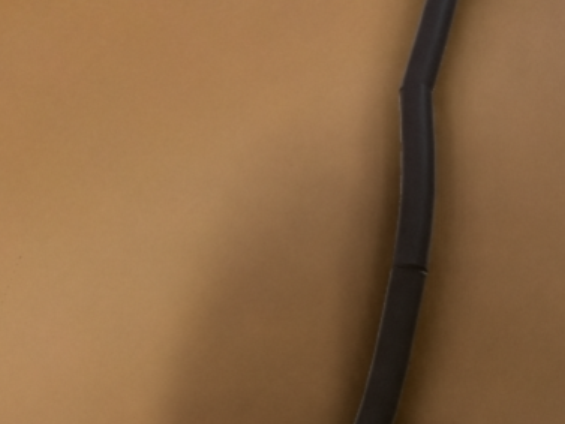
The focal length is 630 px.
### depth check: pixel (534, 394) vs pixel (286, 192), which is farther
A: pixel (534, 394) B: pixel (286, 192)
B

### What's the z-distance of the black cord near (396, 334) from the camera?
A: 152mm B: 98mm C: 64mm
B

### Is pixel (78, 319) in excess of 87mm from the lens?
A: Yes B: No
A

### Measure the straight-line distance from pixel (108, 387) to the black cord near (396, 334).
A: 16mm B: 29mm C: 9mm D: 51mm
D

